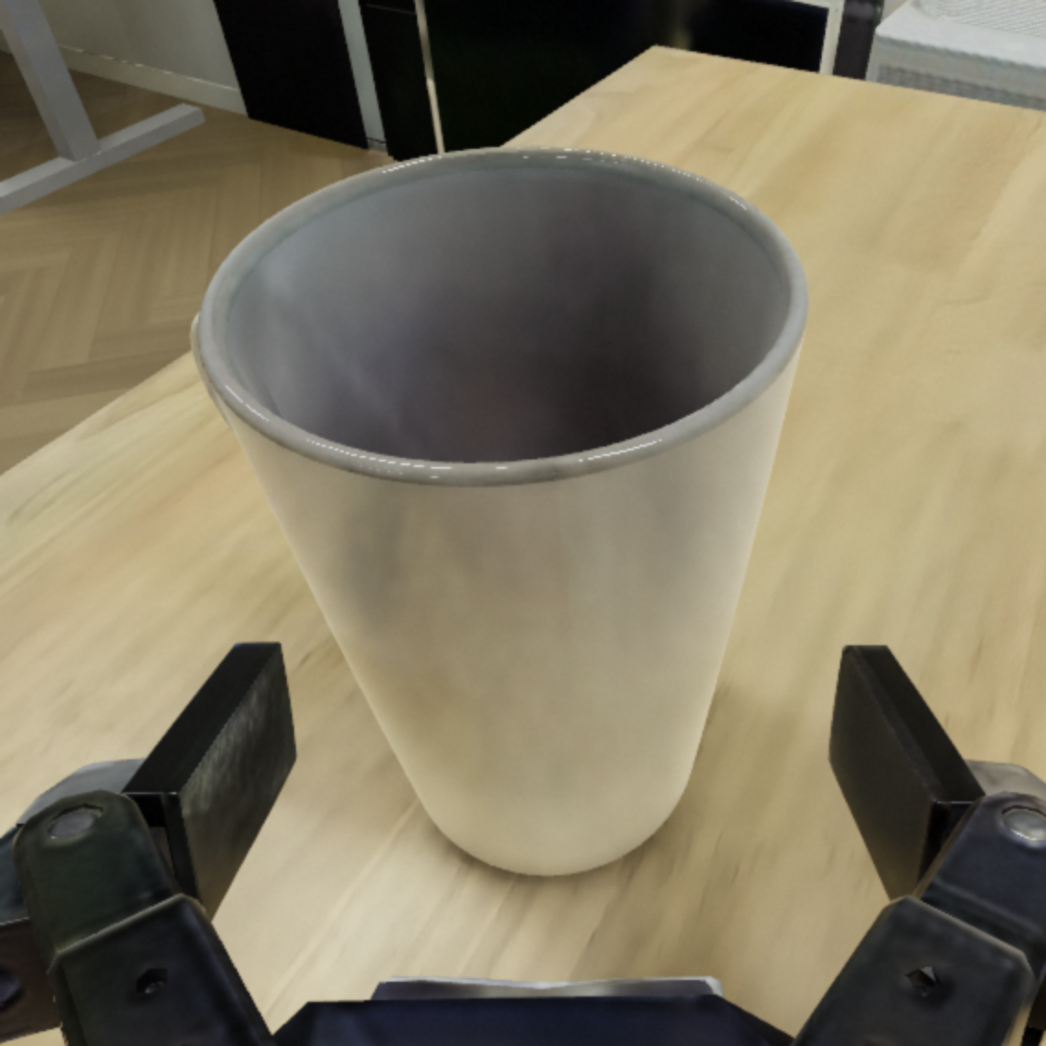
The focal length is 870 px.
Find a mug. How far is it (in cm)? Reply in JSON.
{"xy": [561, 506], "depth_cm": 9.7}
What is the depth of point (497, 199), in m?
0.155
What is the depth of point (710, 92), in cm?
50.3
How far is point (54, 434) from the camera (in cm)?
135.0
